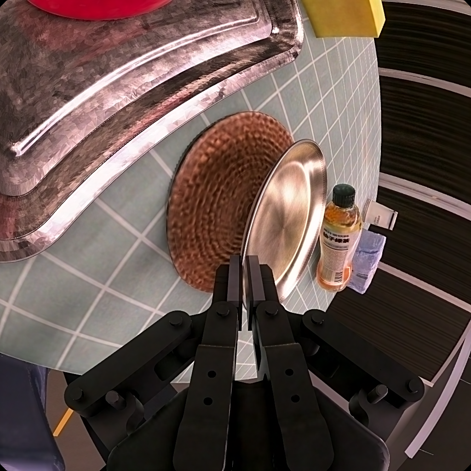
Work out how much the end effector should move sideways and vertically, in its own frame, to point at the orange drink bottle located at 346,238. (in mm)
144 right / 60 down
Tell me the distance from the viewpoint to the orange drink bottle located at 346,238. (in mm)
279
